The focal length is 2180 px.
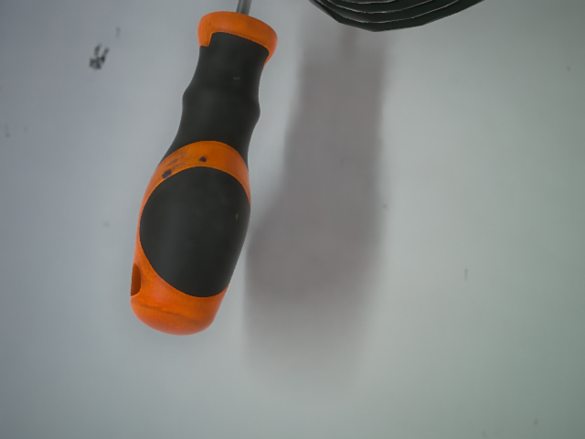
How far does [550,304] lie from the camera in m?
0.56

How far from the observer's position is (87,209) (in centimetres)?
56.2

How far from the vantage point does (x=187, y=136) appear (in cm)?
52.4

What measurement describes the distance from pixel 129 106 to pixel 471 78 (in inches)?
3.56

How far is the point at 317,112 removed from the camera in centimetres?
57.1

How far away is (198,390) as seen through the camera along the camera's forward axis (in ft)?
1.81

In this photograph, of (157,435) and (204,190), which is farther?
(157,435)

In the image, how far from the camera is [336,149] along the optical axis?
56.9cm

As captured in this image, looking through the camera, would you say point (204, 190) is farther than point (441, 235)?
No

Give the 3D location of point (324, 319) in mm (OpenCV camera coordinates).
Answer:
(8, 26, 557)

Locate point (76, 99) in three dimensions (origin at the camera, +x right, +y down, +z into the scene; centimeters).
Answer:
(-5.6, -3.1, 56.9)

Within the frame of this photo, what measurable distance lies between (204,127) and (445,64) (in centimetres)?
8.4

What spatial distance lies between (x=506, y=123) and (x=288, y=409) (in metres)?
0.10

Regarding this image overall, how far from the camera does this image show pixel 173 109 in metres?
0.57

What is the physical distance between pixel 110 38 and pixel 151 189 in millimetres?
69

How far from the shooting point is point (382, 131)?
1.873 ft

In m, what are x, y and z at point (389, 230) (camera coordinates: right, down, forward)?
(0.025, 0.003, 0.564)

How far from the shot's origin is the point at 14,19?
1.883 ft

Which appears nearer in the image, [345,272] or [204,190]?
[204,190]

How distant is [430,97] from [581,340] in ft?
0.25

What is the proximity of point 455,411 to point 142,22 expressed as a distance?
0.13 m
